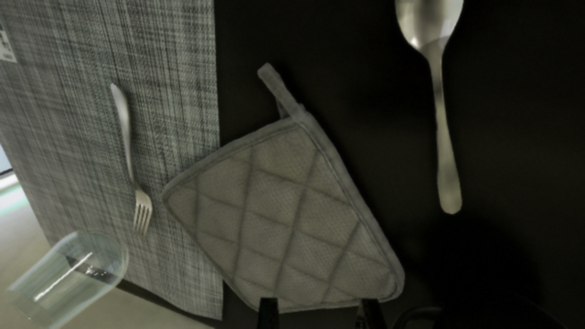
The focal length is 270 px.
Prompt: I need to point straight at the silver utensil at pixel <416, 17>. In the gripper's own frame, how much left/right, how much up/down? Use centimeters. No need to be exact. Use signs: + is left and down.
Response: [-6, -11]

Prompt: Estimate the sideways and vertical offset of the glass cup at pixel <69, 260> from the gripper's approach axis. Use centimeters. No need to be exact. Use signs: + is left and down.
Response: [27, 13]

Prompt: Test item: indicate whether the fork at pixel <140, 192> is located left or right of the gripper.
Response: left

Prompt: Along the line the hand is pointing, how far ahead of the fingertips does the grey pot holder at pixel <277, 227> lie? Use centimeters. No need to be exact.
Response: 13

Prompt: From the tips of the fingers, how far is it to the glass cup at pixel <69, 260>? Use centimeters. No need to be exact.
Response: 33

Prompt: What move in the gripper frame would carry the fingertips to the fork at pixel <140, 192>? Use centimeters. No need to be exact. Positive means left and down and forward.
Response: [19, 7, 19]

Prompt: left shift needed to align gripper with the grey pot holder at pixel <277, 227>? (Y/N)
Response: Y.

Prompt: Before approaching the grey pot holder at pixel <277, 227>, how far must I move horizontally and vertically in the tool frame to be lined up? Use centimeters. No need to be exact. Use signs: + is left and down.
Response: [3, 7]

